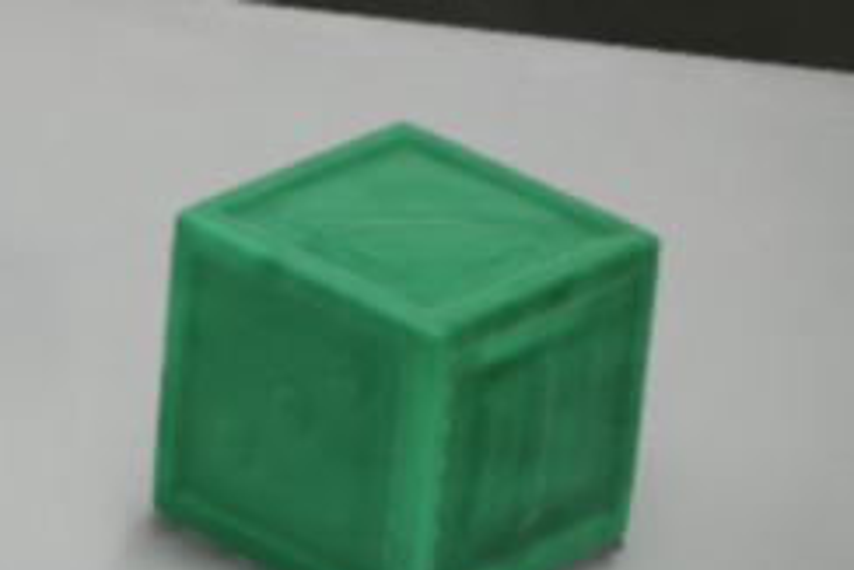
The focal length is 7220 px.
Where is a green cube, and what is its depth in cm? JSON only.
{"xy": [327, 421], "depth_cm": 110.6}
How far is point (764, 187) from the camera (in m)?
1.260
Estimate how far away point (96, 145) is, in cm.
126.0
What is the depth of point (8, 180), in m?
1.245
